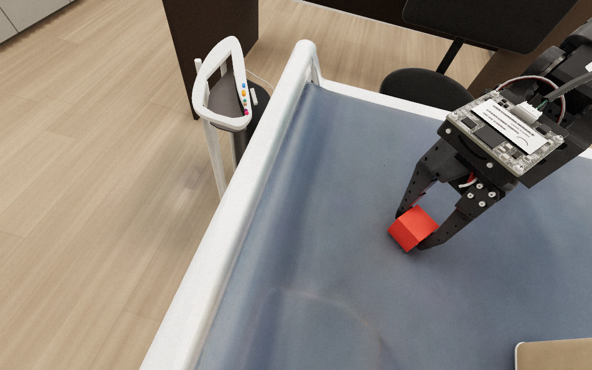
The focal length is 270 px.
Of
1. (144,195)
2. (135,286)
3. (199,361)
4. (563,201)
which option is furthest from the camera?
(144,195)

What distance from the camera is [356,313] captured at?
24.2cm

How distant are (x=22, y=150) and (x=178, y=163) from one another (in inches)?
24.92

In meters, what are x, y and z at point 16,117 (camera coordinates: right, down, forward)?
(-1.261, -0.306, 1.211)

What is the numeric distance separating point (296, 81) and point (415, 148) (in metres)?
0.187

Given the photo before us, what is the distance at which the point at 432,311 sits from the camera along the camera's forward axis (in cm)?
25.0

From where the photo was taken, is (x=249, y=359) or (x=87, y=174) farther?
(x=87, y=174)

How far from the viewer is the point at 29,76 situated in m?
1.358

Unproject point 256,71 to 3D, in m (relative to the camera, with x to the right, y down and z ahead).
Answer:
(-0.235, -0.670, 1.593)

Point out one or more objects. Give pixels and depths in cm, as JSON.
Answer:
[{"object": "red cube", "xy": [409, 236], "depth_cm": 26.0}]

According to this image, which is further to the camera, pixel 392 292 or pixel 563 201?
pixel 563 201

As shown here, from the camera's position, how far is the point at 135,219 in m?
1.014

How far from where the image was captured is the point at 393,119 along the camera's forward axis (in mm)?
393

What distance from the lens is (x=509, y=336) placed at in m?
0.246

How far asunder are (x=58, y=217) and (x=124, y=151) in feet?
1.134

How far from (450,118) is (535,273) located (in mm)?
273

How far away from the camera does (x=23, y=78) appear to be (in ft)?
4.418

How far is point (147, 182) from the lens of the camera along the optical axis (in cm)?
110.5
